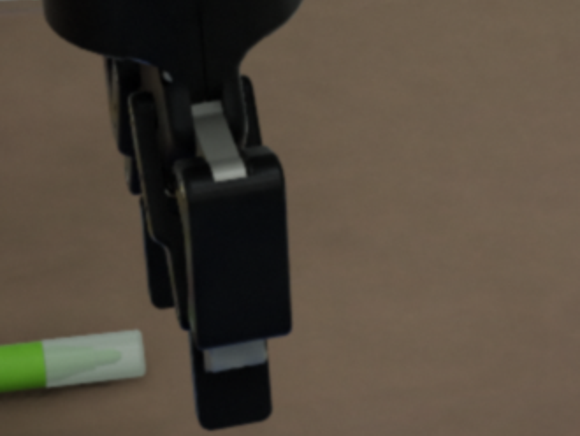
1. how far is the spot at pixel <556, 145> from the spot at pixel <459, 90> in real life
~0.05m
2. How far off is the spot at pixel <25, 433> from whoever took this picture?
~1.19m
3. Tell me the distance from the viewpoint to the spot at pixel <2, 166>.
~1.33m
